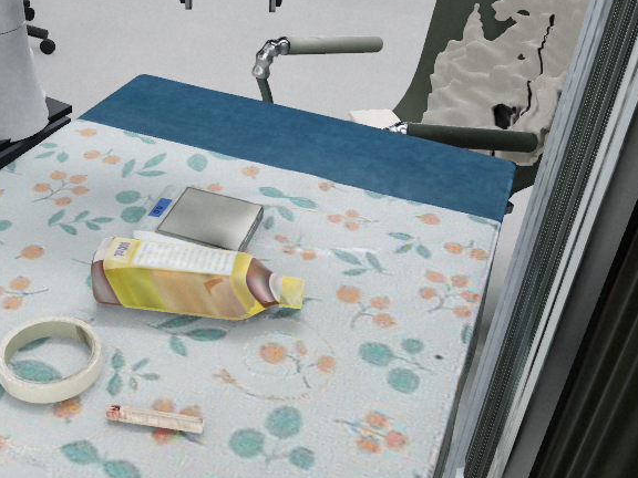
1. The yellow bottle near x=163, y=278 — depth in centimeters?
roughly 72.9 cm
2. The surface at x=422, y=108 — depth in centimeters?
roughly 177.5 cm
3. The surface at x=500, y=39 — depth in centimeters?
roughly 156.0 cm
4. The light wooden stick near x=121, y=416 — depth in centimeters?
roughly 63.9 cm
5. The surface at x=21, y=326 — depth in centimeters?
roughly 69.6 cm
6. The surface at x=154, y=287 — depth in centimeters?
roughly 73.4 cm
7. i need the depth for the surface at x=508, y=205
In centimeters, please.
roughly 155.2 cm
